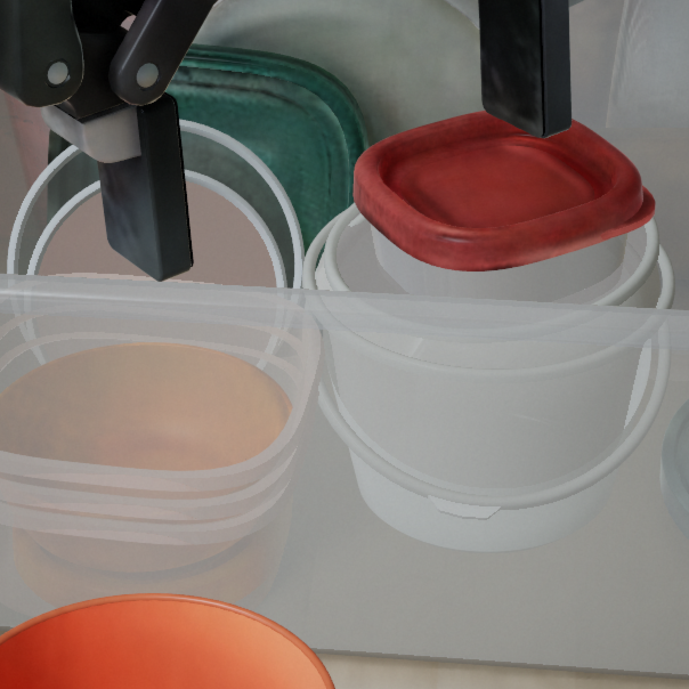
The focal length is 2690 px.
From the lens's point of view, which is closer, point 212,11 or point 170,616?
point 170,616

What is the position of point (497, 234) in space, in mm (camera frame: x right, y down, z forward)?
(37, -27, 649)

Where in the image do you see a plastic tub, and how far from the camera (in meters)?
(146, 485), 0.630 meters

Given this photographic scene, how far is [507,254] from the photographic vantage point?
65.0cm

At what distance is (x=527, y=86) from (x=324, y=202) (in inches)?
8.07

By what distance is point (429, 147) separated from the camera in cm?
69.9

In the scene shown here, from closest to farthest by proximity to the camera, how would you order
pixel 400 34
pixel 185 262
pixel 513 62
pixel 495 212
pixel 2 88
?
pixel 2 88 < pixel 185 262 < pixel 513 62 < pixel 495 212 < pixel 400 34

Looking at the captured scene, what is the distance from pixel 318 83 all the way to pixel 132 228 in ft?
0.744

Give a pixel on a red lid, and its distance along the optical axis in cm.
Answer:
[453, 212], 67.2 cm

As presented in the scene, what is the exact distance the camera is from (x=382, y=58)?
29.18 inches

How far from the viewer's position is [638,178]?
2.201 ft

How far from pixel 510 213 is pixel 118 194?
0.174 meters

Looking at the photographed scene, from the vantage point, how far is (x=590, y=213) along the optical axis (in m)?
0.656

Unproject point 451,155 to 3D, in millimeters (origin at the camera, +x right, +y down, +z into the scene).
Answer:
(28, -49, 698)

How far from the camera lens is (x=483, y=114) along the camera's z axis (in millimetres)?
704

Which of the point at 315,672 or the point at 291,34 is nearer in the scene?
the point at 315,672

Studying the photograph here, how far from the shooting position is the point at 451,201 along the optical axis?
0.677 metres

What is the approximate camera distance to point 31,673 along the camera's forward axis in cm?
52.5

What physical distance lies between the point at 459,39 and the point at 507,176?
0.210 ft
